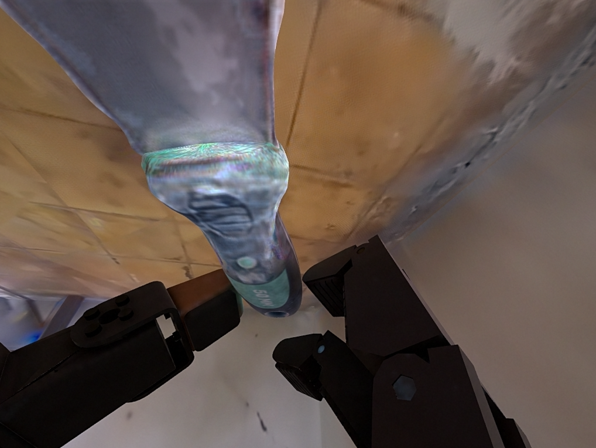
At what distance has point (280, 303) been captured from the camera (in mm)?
90

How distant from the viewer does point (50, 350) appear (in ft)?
0.205

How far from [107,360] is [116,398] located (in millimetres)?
18

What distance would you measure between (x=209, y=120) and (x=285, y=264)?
0.049 metres

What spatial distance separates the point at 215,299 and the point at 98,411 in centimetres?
4.7

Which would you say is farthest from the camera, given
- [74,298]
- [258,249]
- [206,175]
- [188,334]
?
[74,298]

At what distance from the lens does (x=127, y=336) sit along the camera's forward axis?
0.067 meters

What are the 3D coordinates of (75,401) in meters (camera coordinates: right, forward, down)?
(-0.068, 0.061, 0.054)

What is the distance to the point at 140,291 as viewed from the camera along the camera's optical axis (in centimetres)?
7.9

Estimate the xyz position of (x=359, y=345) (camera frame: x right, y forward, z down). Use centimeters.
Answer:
(1.4, 4.5, 2.7)

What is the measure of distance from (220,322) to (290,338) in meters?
0.047

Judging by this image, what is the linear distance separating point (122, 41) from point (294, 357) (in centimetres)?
12.1

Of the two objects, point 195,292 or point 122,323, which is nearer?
point 122,323

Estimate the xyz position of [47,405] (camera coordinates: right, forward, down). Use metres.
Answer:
(-0.070, 0.056, 0.051)

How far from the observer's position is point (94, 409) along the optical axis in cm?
6.5

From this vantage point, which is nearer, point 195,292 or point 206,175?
point 206,175

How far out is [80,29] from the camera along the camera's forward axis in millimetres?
29

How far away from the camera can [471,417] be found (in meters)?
0.026

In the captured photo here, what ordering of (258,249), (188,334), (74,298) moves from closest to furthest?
(258,249) < (188,334) < (74,298)

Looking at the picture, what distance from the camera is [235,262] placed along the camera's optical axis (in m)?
0.065

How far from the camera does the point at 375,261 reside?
69 mm

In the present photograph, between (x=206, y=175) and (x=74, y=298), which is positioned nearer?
(x=206, y=175)
